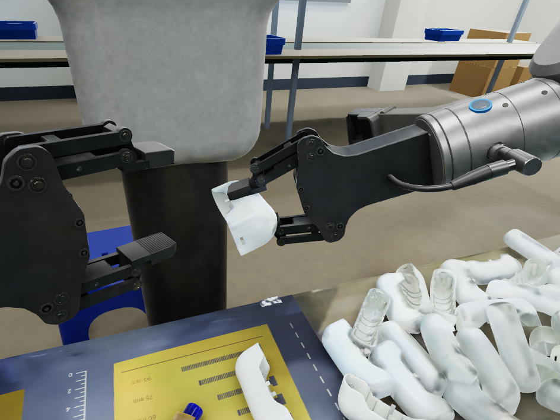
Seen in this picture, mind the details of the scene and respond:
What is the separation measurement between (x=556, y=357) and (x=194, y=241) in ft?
1.519

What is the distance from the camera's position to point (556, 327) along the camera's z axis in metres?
0.445

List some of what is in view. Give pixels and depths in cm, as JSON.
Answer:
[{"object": "white casing", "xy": [257, 228], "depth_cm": 24.1}]

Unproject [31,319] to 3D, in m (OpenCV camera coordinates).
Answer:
(-0.980, 0.431, 1.271)

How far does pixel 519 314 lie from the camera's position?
455mm

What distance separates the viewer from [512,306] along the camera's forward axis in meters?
0.423

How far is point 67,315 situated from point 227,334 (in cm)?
28.1

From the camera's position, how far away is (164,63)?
0.297m

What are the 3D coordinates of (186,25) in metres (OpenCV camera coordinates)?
(-0.077, -0.150, 0.290)

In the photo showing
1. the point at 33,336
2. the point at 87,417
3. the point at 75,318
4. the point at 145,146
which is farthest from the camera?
the point at 33,336

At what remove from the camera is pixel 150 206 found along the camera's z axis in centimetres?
38.6

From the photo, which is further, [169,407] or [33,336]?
[33,336]

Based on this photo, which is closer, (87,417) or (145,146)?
(145,146)

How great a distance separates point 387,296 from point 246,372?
0.702 feet

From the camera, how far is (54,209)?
0.465 feet

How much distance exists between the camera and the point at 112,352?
15.02 inches

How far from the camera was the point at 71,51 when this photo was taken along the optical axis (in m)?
0.280

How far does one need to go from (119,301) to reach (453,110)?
2.992ft
